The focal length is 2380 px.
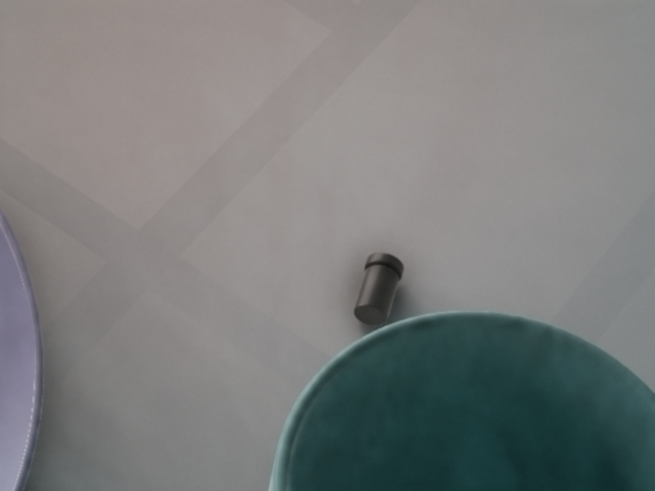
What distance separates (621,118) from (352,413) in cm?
16.9

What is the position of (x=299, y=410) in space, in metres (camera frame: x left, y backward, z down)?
(0.005, -0.419, 0.029)

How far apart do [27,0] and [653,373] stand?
0.179 m

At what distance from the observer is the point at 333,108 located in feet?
1.904

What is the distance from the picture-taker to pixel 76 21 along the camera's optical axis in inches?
23.06

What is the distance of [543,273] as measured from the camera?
22.06 inches

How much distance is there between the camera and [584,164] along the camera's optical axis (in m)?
0.580

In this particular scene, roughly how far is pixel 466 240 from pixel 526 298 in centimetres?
2.0

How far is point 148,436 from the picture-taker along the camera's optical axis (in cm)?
52.3

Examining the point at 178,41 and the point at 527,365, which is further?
the point at 178,41

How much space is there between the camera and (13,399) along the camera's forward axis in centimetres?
49.7

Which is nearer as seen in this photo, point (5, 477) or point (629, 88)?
point (5, 477)

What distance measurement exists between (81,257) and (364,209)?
69 millimetres

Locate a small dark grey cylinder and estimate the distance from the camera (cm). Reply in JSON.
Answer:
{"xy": [385, 267], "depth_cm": 54.6}

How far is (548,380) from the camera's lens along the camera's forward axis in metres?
0.447

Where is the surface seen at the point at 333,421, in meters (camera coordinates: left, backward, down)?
(-0.001, -0.444, 0.033)

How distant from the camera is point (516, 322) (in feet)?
1.430

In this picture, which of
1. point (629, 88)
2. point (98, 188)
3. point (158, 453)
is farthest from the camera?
point (629, 88)
